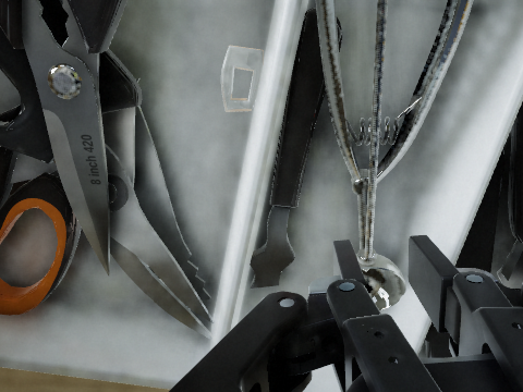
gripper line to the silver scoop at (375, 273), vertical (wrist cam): down by 0.039 meters
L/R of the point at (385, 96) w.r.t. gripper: right
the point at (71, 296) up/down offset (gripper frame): down by 0.051 meters
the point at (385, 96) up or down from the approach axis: up
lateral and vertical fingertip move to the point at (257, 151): left by 0.050 meters; up by 0.044 meters
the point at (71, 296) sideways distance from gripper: left by 0.166 meters
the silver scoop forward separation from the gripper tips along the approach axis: 0.063 meters
